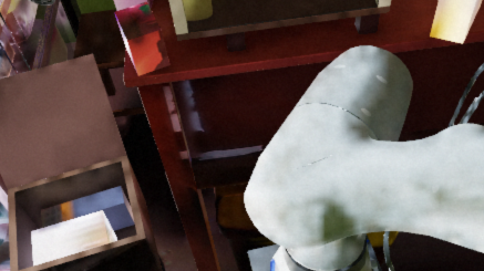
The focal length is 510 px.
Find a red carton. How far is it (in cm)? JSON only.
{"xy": [131, 19], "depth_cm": 67.7}
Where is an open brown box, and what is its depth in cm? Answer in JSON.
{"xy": [41, 124], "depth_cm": 96.0}
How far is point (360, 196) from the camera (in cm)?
45.3
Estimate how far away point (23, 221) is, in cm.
102.6
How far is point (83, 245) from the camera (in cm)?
96.2
